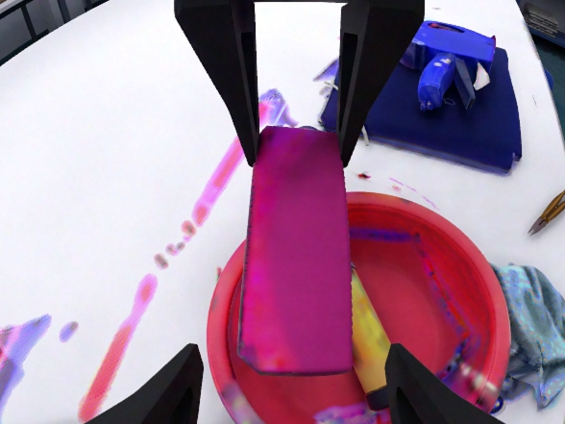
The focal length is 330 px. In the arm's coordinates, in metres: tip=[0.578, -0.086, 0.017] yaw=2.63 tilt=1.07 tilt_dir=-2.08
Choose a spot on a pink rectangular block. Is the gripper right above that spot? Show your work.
Pink rectangular block: at (277, 309)
Where the gripper would land: (293, 384)
Error right in the image ≈ -0.006 m
Error up in the image ≈ 0.014 m
Image right, in the arm's axes = (cos(yaw), sin(yaw)) = (cos(2.63), sin(2.63)) = (-0.872, 0.490)
Image up, in the arm's axes = (-sin(yaw), cos(yaw)) = (-0.490, -0.872)
Move = error right × image right + error up × image up = -0.006 × (-0.872, 0.490) + 0.014 × (-0.490, -0.872) = (-0.002, -0.015) m
Target = tip + move = (0.578, -0.086) + (-0.002, -0.015) = (0.576, -0.101) m
Length of the move = √((-0.002)² + (-0.015)²) = 0.015 m
Lined up (within 0.02 m)? 0.015 < 0.02, so yes
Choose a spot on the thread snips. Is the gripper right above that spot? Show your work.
Thread snips: at (549, 212)
Where the gripper would land: (293, 384)
Error right in the image ≈ 0.258 m
Error up in the image ≈ 0.123 m
Image right, in the arm's axes = (cos(yaw), sin(yaw)) = (cos(2.63), sin(2.63)) = (-0.872, 0.490)
Image up, in the arm's axes = (-sin(yaw), cos(yaw)) = (-0.490, -0.872)
Move = error right × image right + error up × image up = 0.258 × (-0.872, 0.490) + 0.123 × (-0.490, -0.872) = (-0.285, 0.019) m
Target = tip + move = (0.578, -0.086) + (-0.285, 0.019) = (0.293, -0.067) m
Length of the move = √((-0.285)² + 0.019²) = 0.286 m
Lined up (within 0.02 m)? 0.286 ≥ 0.02, so no
